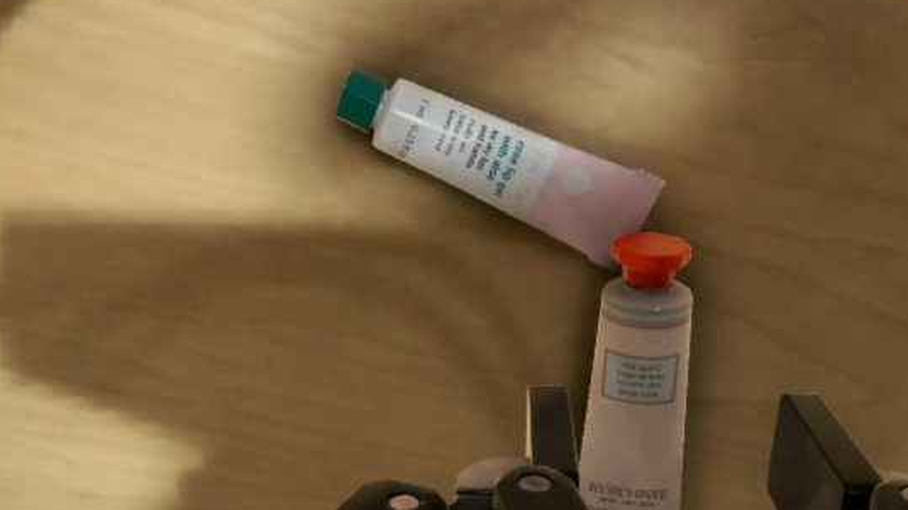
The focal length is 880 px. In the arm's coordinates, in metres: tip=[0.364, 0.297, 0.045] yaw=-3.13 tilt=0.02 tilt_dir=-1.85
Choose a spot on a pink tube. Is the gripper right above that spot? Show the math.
Pink tube: at (654, 378)
Where the gripper would land: (646, 380)
Offset right in the image ~ 0.002 m
Offset up in the image ~ 0.000 m
Image right, in the arm's axes = (cos(yaw), sin(yaw)) = (cos(-3.13), sin(-3.13)) = (-1.000, -0.012)
Image up, in the arm's axes = (-sin(yaw), cos(yaw)) = (0.012, -1.000)
Move = offset right * image right + offset up * image up = 0.002 * (-1.000, -0.012) + 0.000 * (0.012, -1.000) = (-0.002, 0.000) m
Target = tip + move = (0.364, 0.297) + (-0.002, 0.000) = (0.362, 0.297) m
Distance to move = sqrt((-0.002)**2 + 0.000**2) = 0.002 m
Lined up (within 0.02 m)? 0.002 < 0.02, so yes
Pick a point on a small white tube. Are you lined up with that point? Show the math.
Small white tube: at (400, 121)
Where the gripper would land: (646, 380)
Offset right in the image ~ -0.055 m
Offset up in the image ~ 0.055 m
Image right, in the arm's axes = (cos(yaw), sin(yaw)) = (cos(-3.13), sin(-3.13)) = (-1.000, -0.012)
Image up, in the arm's axes = (-sin(yaw), cos(yaw)) = (0.012, -1.000)
Move = offset right * image right + offset up * image up = -0.055 * (-1.000, -0.012) + 0.055 * (0.012, -1.000) = (0.056, -0.054) m
Target = tip + move = (0.364, 0.297) + (0.056, -0.054) = (0.420, 0.243) m
Distance to move = sqrt(0.056**2 + (-0.054)**2) = 0.078 m
Lined up (within 0.02 m)? 0.078 >= 0.02, so no
